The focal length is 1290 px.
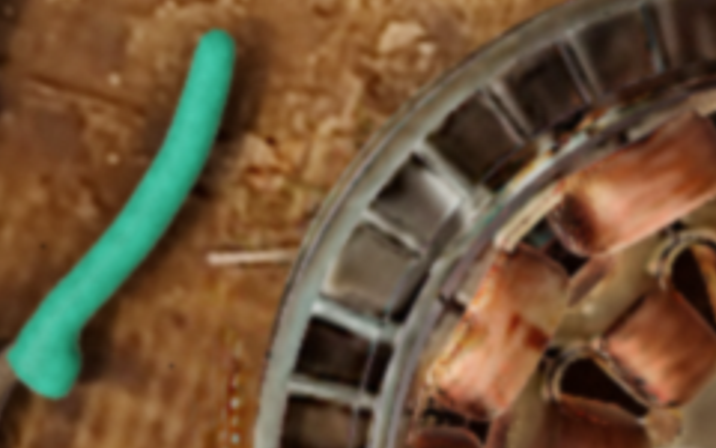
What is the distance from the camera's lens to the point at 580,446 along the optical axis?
0.19 m

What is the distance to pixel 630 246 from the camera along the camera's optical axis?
0.20 metres

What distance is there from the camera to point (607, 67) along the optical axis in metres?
0.22

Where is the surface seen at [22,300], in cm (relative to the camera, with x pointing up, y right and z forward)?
(-1.5, -6.8, 26.2)

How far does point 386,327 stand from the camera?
0.21m

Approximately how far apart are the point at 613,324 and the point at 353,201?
4.7 cm

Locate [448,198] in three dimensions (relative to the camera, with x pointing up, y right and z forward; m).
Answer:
(0.004, 0.015, 0.219)

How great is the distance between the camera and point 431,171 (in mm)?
218

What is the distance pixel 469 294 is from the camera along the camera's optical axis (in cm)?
19.7

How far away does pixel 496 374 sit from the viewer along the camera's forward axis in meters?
0.19

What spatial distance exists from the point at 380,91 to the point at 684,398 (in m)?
0.10

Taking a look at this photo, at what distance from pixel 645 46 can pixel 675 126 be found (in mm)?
32

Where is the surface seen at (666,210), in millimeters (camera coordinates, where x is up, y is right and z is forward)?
(2, 45, 189)

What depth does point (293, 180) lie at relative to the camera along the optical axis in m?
0.26

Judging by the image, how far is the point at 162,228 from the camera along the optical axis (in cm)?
25.1
